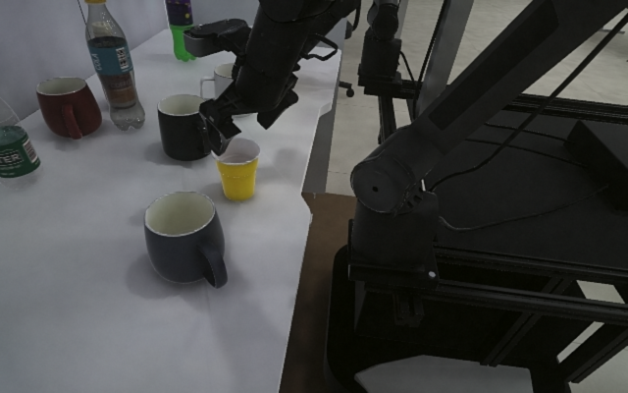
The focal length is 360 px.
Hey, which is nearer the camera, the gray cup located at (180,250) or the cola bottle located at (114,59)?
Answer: gray cup
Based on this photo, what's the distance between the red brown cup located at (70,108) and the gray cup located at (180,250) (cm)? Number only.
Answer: 40.2
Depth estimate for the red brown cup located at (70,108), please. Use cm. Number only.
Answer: 61.6
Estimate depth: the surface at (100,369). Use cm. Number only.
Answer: 36.4
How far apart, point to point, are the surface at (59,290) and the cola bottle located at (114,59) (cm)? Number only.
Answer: 39.0
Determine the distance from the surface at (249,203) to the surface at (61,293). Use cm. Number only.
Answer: 26.7
